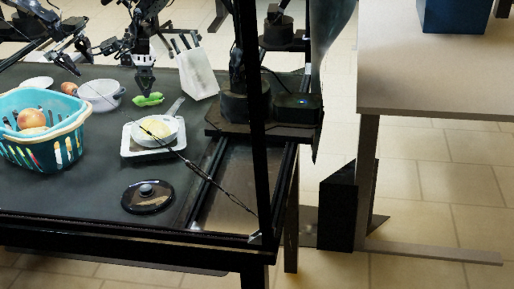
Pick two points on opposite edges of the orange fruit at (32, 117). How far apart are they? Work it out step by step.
Real size ≈ 6.4 cm
Edges: (17, 120), (44, 115)
Size in pixels = √((44 − 17)² + (120 − 115)²) = 27 px
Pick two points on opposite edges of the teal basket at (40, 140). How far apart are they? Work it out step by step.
Real size ≈ 19.9 cm
Edges: (31, 169), (49, 89)
Size in pixels = √((49 − 31)² + (169 − 89)²) = 82 px
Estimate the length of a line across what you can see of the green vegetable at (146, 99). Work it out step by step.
Real size ≈ 7.6 cm
Edges: (134, 102), (161, 97)
Size in pixels = √((161 − 134)² + (102 − 97)²) = 27 px
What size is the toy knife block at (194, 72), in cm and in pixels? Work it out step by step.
Real size ≈ 14.2 cm
Edges: (186, 50), (204, 97)
Size in pixels = √((204 − 186)² + (97 − 50)²) = 50 px
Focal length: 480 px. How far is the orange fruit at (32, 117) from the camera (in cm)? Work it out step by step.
Distance = focal length × real size / size in pixels = 480 × 6.4 / 27 = 113.8 cm
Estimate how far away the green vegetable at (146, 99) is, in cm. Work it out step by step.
Distance = focal length × real size / size in pixels = 480 × 7.6 / 27 = 135.1 cm
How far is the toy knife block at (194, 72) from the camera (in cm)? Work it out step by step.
Distance = focal length × real size / size in pixels = 480 × 14.2 / 50 = 136.3 cm
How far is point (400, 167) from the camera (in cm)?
235.0
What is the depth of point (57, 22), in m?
1.367
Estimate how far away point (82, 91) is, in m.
1.380
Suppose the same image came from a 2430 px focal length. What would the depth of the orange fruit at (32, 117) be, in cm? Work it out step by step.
Distance = focal length × real size / size in pixels = 2430 × 6.4 / 27 = 576.0 cm
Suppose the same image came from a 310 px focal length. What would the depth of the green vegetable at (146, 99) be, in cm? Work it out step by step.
Distance = focal length × real size / size in pixels = 310 × 7.6 / 27 = 87.3 cm
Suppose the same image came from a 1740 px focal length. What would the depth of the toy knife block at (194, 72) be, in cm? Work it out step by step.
Distance = focal length × real size / size in pixels = 1740 × 14.2 / 50 = 494.2 cm
